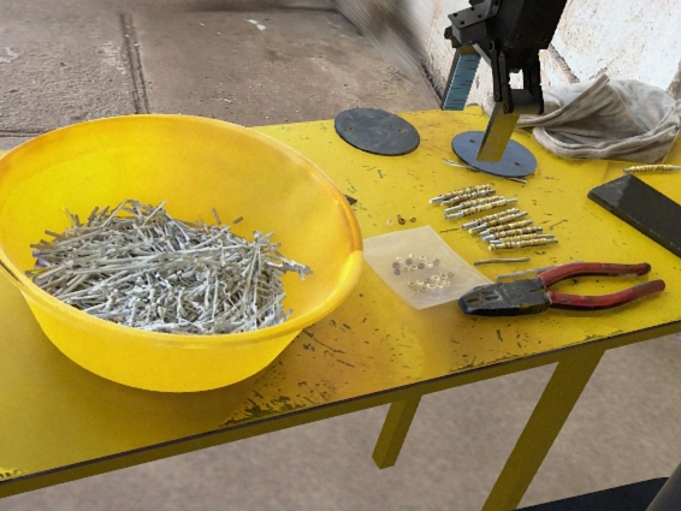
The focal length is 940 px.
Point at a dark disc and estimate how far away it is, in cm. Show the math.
Location: (375, 141)
Edges: (334, 121), (419, 142)
Apparent span = sqrt((419 - 334)^2 + (142 - 121)^2) = 88 px
Physical span ≈ 8.7 cm
Distance from the camera = focal length * physical span / apparent span = 940 * 8.7 / 88 = 92.9 cm
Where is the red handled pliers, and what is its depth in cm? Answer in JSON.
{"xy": [480, 304], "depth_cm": 74.7}
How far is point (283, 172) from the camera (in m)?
0.725
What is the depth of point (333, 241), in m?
0.680
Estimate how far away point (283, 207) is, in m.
0.728
